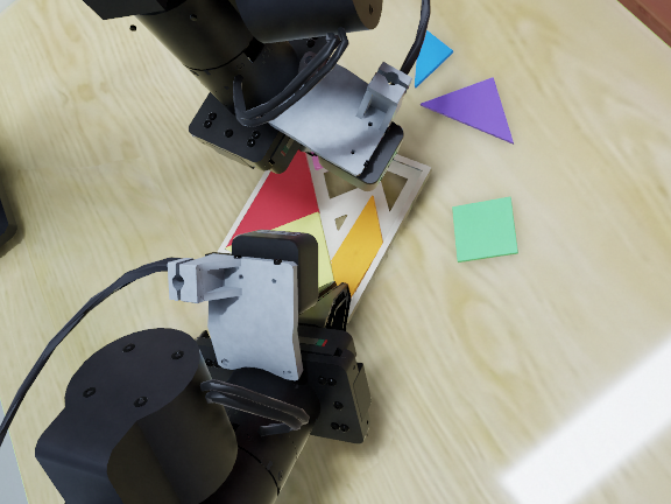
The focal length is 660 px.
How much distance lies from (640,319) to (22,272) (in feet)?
1.679

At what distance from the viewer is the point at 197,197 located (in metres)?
0.551

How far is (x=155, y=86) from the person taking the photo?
2.008 ft

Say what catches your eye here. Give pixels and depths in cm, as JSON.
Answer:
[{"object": "white tangram board", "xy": [352, 204], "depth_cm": 48.9}]

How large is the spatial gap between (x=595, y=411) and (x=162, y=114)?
1.428 ft

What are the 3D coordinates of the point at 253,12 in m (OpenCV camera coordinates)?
(-0.039, -0.115, 0.317)

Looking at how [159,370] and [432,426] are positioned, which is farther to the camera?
[432,426]

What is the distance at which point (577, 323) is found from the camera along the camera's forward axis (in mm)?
403

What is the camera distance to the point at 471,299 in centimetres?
43.4

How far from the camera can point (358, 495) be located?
42.2 centimetres

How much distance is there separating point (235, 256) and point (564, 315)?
0.210 m

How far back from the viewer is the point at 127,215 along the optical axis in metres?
0.575

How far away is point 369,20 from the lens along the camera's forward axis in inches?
12.64

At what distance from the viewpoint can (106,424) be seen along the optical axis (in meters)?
0.255

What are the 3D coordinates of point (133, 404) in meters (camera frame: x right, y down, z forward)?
(-0.079, 0.060, 0.261)

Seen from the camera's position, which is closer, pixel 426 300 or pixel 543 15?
pixel 426 300

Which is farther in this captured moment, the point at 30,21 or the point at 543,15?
the point at 30,21

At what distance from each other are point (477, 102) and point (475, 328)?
0.548ft
